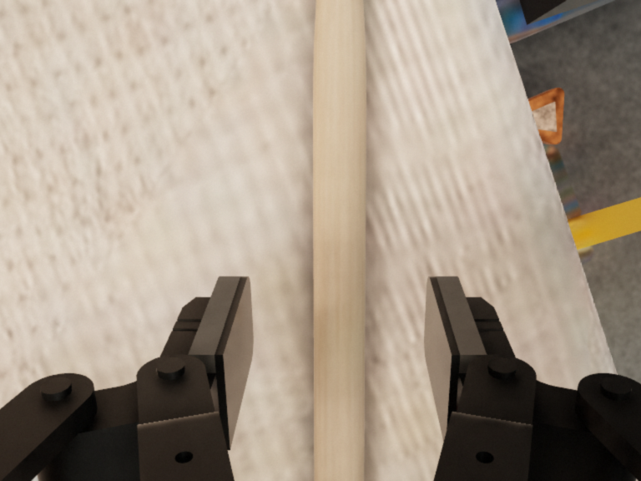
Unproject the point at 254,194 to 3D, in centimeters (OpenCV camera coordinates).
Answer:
(-2.2, -1.5, 24.7)

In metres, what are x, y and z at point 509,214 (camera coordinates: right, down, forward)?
(0.063, -0.009, 0.246)

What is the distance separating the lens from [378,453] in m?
0.258

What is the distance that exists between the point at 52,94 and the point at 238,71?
61 mm

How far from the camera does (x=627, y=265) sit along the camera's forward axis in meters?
0.992

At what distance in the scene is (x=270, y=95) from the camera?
0.243 meters

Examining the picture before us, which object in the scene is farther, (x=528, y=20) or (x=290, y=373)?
(x=528, y=20)

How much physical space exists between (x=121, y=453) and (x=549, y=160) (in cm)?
92.4

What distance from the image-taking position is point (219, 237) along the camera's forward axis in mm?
249

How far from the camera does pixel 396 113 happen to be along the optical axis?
242 millimetres

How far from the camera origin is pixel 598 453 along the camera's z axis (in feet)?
0.402

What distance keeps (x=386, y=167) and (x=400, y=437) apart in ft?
0.309

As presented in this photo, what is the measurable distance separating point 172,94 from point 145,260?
0.056m

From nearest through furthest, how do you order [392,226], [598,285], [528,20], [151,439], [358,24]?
[151,439] < [358,24] < [392,226] < [528,20] < [598,285]

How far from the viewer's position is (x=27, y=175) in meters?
0.247

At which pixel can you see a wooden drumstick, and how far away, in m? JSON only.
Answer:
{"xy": [343, 23], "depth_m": 0.223}

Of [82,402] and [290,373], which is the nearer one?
[82,402]

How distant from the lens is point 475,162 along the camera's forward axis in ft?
0.800
